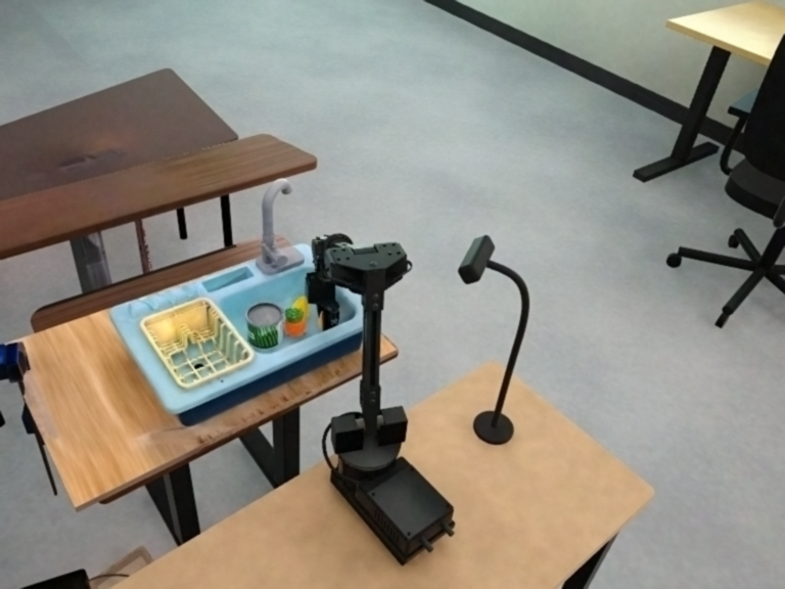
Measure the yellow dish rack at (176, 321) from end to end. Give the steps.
True size ≈ 13.4 cm
Edge pixels: (162, 363), (227, 320)
Apparent size = √((227 - 162)² + (363 - 320)²) = 78 px
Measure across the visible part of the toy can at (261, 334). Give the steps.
True size ≈ 6.0 cm
Edge pixels: (247, 335), (281, 334)
Apparent size = √((281 - 247)² + (335 - 334)²) = 34 px
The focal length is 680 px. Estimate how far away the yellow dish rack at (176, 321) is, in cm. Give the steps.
Depth = focal length · true size / apparent size = 680 · 13.4 / 78 = 116.8 cm
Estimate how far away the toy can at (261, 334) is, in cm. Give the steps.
Depth = focal length · true size / apparent size = 680 · 6.0 / 34 = 120.0 cm
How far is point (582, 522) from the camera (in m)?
1.08
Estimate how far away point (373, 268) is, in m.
0.85
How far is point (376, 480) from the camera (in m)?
1.01
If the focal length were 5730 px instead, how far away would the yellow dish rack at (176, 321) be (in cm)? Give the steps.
Depth = focal length · true size / apparent size = 5730 · 13.4 / 78 = 984.4 cm
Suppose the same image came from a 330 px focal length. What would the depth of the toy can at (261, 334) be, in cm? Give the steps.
Depth = focal length · true size / apparent size = 330 · 6.0 / 34 = 58.2 cm
